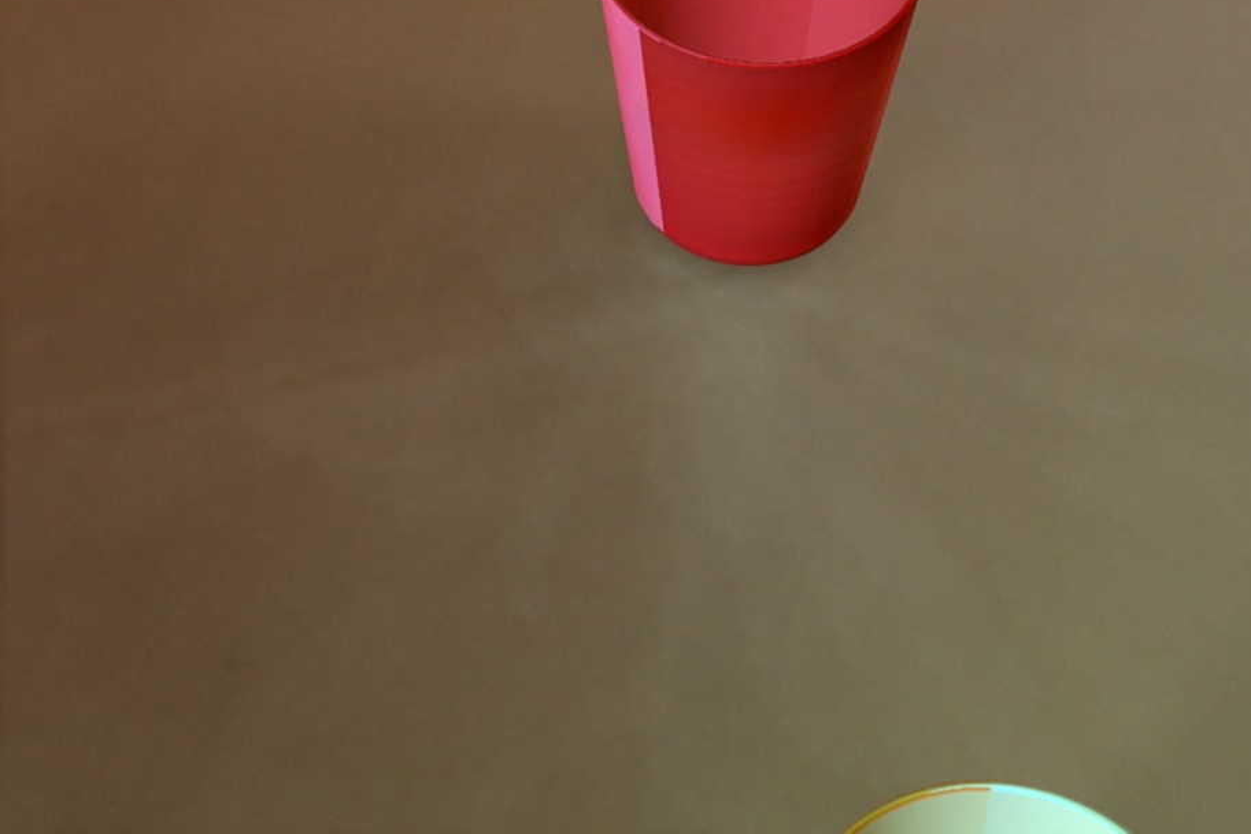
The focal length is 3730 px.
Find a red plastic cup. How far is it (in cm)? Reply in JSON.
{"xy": [707, 69], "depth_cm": 82.5}
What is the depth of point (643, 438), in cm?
86.0
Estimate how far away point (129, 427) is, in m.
0.858
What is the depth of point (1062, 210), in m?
0.909
